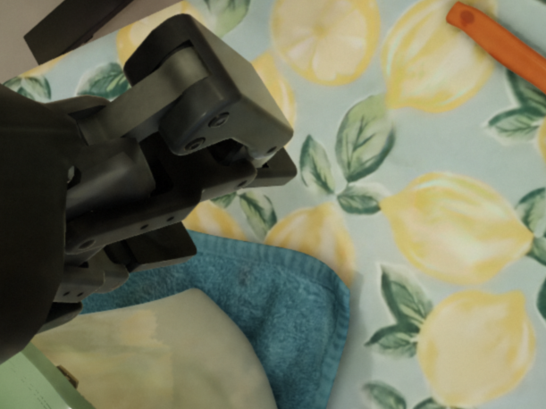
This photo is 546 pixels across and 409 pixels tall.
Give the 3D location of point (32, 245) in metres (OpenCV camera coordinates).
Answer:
(-0.051, 0.009, 0.197)

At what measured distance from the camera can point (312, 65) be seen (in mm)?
620

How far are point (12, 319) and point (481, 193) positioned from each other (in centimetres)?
42.5

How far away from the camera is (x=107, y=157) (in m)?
0.219

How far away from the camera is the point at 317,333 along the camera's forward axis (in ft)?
2.068

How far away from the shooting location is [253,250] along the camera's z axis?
2.115 feet

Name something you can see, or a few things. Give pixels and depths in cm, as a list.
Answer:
- kitchen utensil (495,36): 55.9 cm

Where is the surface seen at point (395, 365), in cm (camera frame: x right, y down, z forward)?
(8.1, 10.7, 61.2)

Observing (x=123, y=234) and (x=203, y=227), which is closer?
(x=123, y=234)

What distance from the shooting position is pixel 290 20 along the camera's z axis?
2.048 feet

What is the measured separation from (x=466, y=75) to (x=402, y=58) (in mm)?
43

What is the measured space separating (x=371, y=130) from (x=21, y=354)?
277mm

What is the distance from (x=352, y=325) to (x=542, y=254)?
0.442ft

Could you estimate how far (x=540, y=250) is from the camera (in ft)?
1.864

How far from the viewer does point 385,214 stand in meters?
0.607

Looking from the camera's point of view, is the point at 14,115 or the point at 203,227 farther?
the point at 203,227

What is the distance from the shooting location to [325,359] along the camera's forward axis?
0.626m

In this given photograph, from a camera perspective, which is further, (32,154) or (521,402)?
(521,402)
